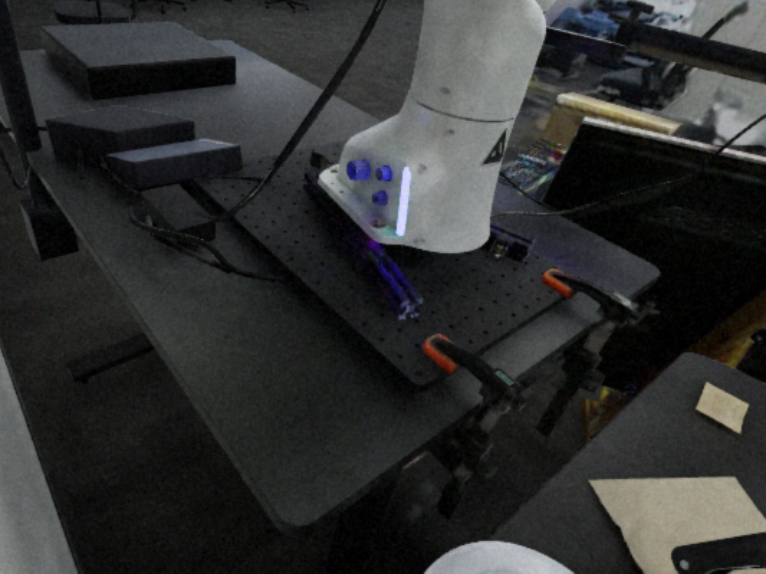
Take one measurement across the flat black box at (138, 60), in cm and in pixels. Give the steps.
Actual span: about 36.0 cm
Endpoints: (56, 63), (235, 57)
Span in pixels = sqrt((235 - 56)^2 + (63 - 57)^2) = 179 px
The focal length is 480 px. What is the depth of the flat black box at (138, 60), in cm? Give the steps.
Depth = focal length * actual span / span in pixels = 480 * 36.0 / 179 = 96.5 cm
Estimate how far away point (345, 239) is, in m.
0.584
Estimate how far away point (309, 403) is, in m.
0.428
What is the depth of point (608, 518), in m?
0.448
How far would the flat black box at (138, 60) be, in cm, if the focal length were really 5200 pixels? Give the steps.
Depth = focal length * actual span / span in pixels = 5200 * 36.0 / 179 = 1045.8 cm
